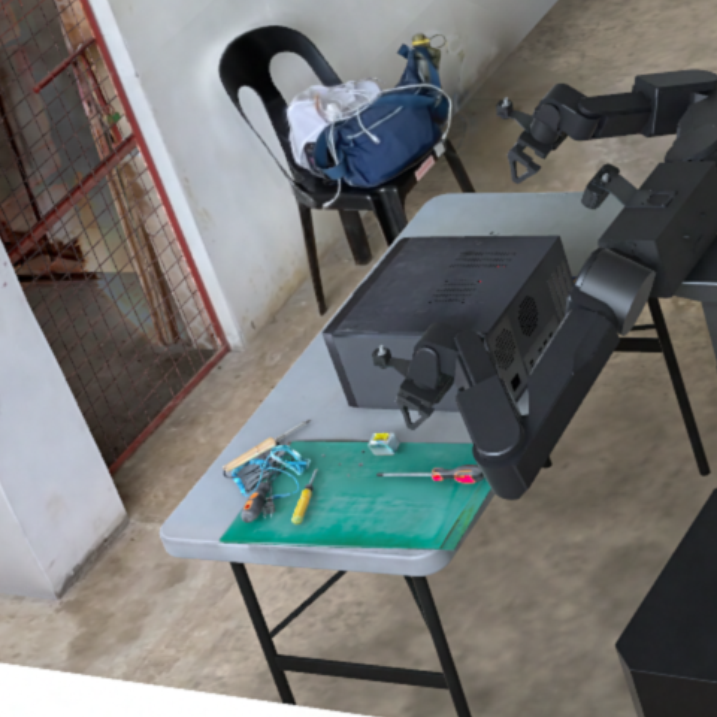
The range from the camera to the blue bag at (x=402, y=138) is 5.69 m.
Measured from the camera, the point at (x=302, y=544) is 3.91 m away.
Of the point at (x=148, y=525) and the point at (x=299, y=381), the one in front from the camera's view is the point at (x=299, y=381).
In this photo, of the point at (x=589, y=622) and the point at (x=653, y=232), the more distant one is the point at (x=589, y=622).
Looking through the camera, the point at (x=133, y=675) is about 4.98 m away.
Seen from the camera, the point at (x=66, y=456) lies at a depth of 5.30 m.
